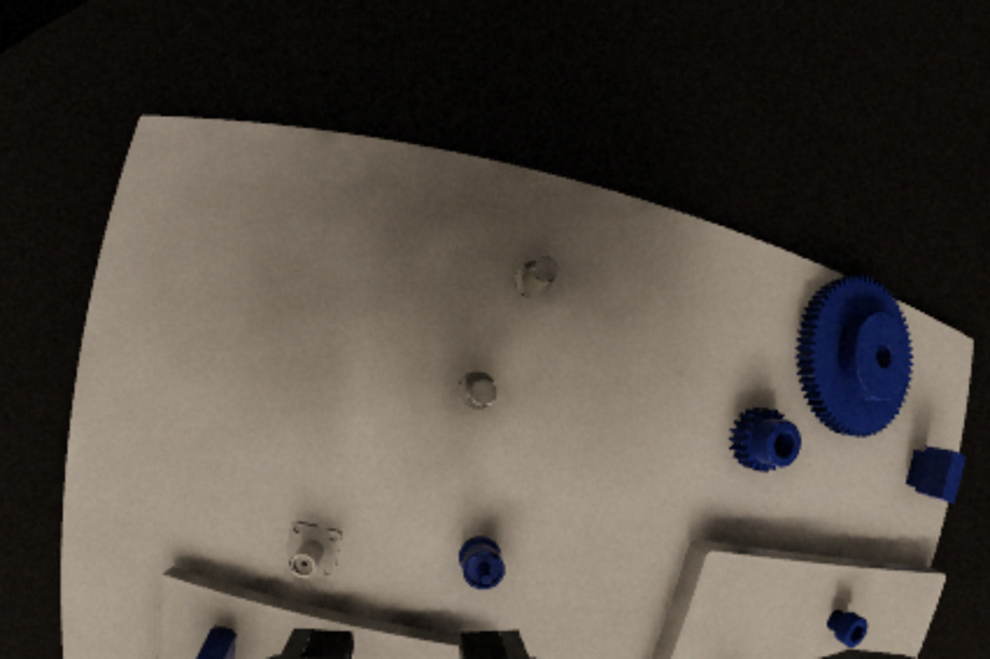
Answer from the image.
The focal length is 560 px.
**Question:** how far the blue toothed disc at (835, 336) from gripper fingers
Answer in a sentence.
**Answer:** The fingertips are 183 millimeters from the blue toothed disc at (835, 336).

**Question:** Lining up with the blue stepped cylinder at (481, 564) — what's the left/right and up/down move for the gripper? Reply in plain English.
**Answer:** 22 millimeters to the right and 12 millimeters up in the gripper's frame.

**Question:** does the gripper's pointing line pass within 15 millimeters of point (338, 536)
(yes/no)
**Answer:** No

**Question:** Along the tool's pointing axis, how far past the tip is the blue toothed cylinder at (753, 431)? Tell me briefly.
**Answer:** Looks like 39 millimeters.

**Question:** Robot, is point (269, 124) under 200 millimeters from your finger tips? (yes/no)
**Answer:** Yes

**Question:** Tell me which way, left or right, the TCP should go for the blue toothed cylinder at (753, 431). Answer in a sentence.
**Answer:** For the blue toothed cylinder at (753, 431), it's right.

**Question:** In the wrist cam view, is the blue toothed cylinder at (753, 431) up or down from where the gripper points, and by how much? Answer in a sentence.
**Answer:** Move 51 millimeters up.

